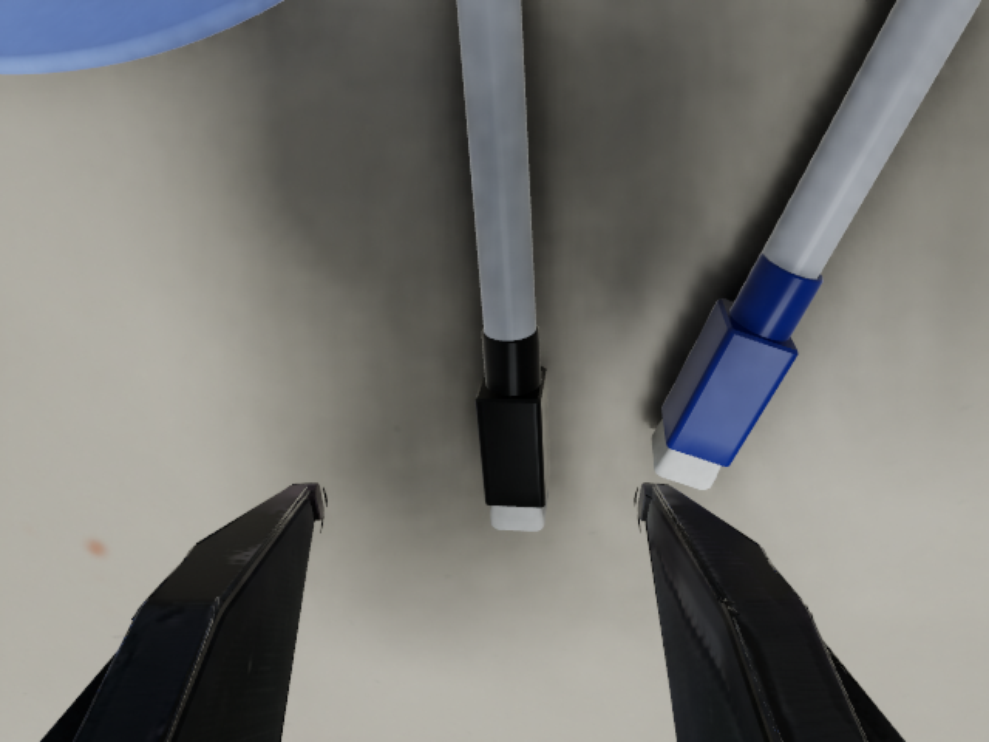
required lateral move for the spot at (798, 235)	Right.
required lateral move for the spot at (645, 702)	Right.
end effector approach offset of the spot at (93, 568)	5 centimeters.
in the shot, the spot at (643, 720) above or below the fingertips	Below.
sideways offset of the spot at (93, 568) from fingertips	Left by 10 centimeters.
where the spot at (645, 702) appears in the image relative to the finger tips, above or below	Below.
